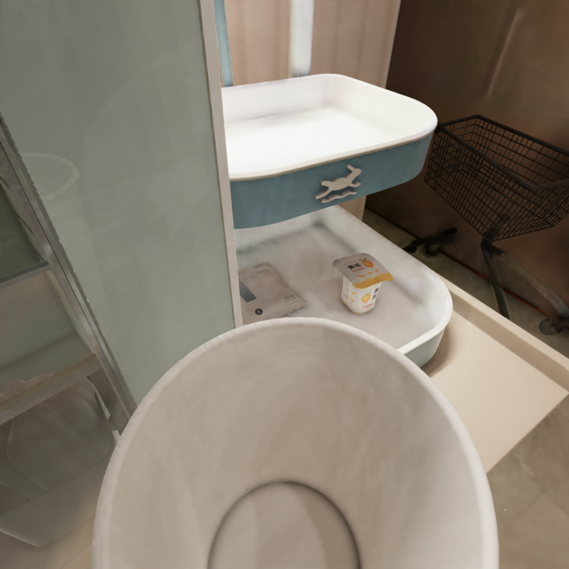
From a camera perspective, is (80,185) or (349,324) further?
(349,324)

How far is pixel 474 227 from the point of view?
141.0cm

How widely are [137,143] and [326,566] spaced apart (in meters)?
0.147

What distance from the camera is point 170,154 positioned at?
115 millimetres

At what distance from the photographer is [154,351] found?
150 millimetres

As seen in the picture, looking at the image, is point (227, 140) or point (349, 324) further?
point (349, 324)

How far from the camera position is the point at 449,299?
469 millimetres

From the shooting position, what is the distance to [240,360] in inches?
3.79

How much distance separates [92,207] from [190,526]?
0.095 metres

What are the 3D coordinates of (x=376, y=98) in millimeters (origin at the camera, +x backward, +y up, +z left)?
(-487, 246, -122)

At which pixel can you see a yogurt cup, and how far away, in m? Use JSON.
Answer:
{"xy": [366, 278], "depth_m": 0.485}

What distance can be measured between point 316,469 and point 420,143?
12.73 inches

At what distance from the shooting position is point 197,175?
12.7 cm

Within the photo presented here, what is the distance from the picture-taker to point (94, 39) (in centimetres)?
8.6

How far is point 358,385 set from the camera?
0.100 meters

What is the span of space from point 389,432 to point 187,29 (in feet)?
0.404

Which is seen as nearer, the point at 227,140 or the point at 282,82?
the point at 227,140

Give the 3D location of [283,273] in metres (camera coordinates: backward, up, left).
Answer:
(-0.589, 0.017, 0.001)
